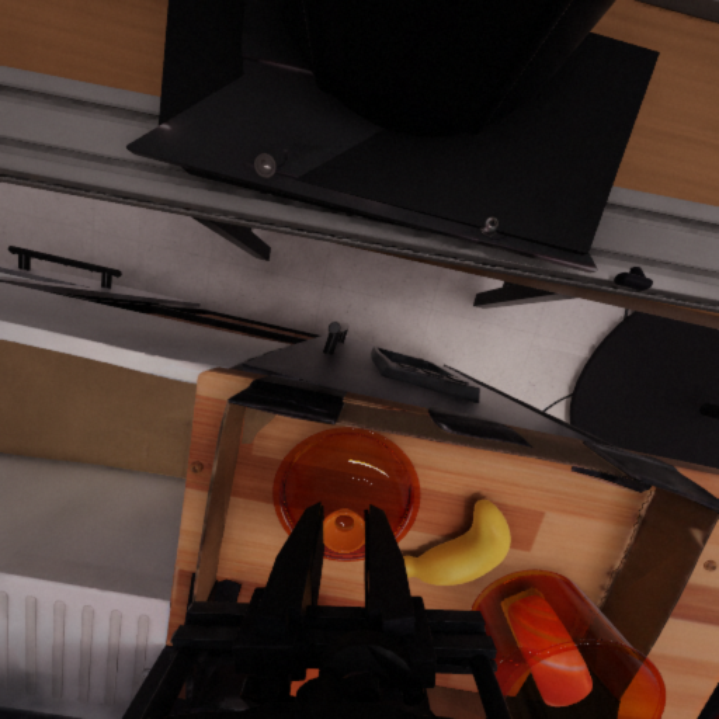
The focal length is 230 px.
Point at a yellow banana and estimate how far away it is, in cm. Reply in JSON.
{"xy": [429, 566], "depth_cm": 13.7}
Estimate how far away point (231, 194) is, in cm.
10.6
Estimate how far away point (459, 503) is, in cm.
14.4
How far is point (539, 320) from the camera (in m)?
0.653
